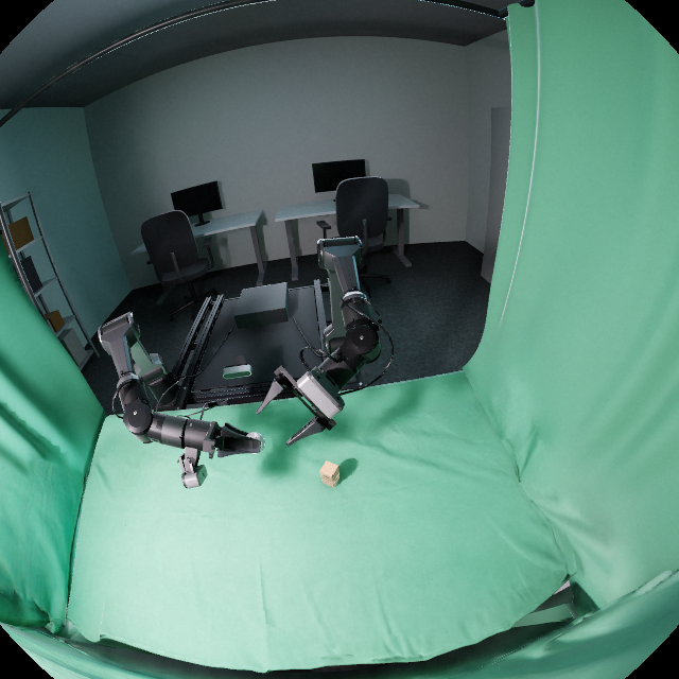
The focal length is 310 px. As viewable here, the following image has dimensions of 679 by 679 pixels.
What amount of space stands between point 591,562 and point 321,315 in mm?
1230

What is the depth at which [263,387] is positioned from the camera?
3.290ft

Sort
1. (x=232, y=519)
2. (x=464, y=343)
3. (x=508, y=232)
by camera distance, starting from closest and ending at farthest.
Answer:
(x=232, y=519), (x=508, y=232), (x=464, y=343)

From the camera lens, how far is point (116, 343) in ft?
1.733

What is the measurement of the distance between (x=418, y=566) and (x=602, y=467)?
400 millimetres

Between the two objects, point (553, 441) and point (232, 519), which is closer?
point (553, 441)

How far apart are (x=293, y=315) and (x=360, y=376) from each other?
0.525 m

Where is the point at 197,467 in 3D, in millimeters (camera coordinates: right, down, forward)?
(-264, 238, 494)

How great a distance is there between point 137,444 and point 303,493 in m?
0.545

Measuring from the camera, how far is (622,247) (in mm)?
298

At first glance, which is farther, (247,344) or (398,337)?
(398,337)

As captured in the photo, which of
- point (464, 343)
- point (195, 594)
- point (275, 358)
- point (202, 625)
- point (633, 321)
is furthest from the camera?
point (464, 343)

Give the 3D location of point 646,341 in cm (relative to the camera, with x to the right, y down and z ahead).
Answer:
(43.6, 0.2, 27.7)

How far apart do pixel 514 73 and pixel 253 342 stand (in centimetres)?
122.1

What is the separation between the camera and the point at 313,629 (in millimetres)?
373

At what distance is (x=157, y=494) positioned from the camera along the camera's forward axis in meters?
0.615

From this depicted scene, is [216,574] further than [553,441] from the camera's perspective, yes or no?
No

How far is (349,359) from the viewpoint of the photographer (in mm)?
517

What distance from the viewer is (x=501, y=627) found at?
316mm

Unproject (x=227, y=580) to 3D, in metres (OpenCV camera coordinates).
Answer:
(-0.227, 0.489, 0.455)

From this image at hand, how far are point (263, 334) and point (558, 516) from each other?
1177 millimetres

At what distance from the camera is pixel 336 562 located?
1.610ft

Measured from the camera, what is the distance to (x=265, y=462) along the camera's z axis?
2.299ft
